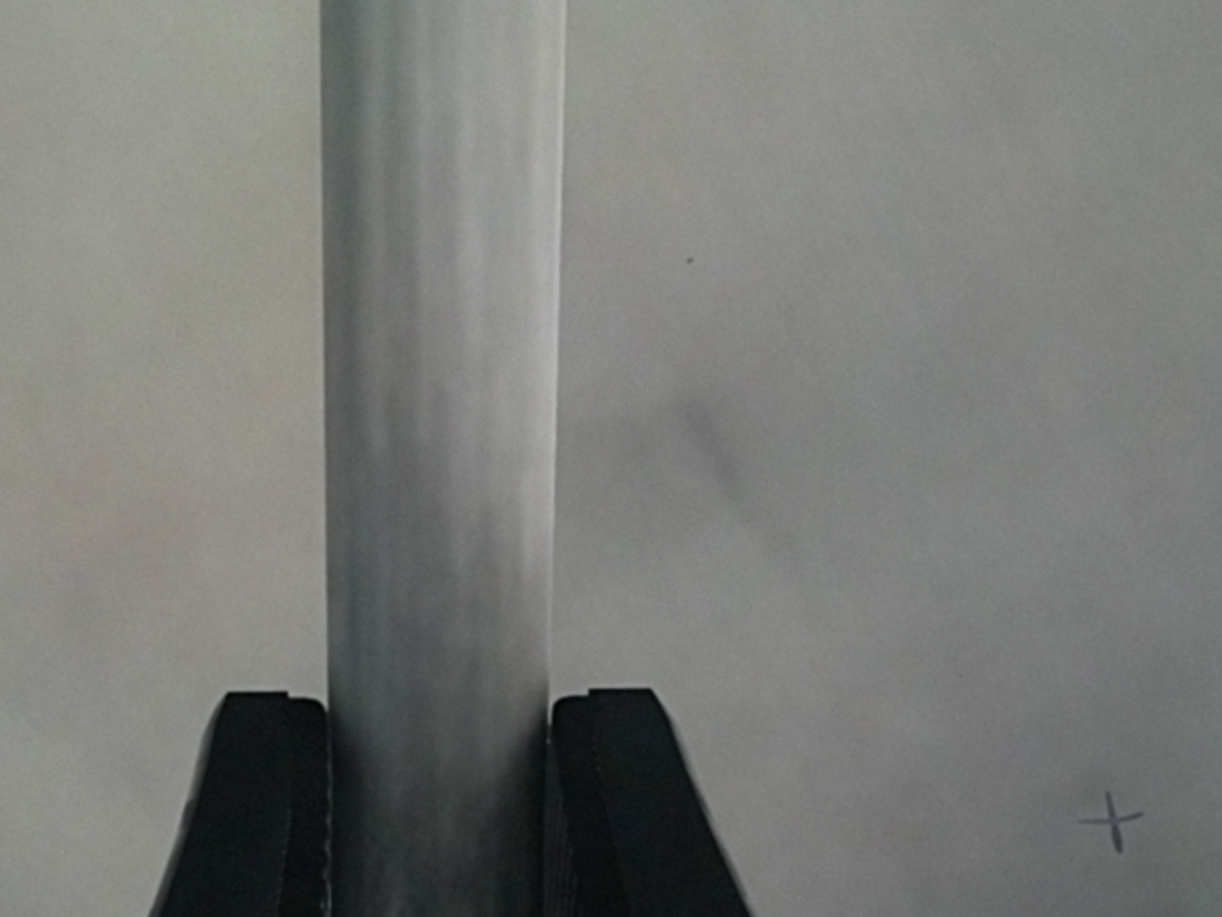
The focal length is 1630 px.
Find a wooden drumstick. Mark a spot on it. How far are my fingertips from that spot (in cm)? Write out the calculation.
Where the fingertips would meet: at (438, 808), depth: about 10.7 cm
Wooden drumstick: at (407, 4), depth: about 8.8 cm
Ahead = object depth - fingertip depth = 8.8 - 10.7 = -1.9 cm
Right of the fingertips: about -0.2 cm
Down from the fingertips: about -4.9 cm
Straight-line distance = sqrt(ahead^2 + right^2 + down^2) = sqrt((-1.9)^2 + (-0.2)^2 + (-4.9)^2) = 5.3 cm
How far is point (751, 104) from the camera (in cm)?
21.1
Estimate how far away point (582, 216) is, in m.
0.214
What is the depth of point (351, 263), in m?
0.094
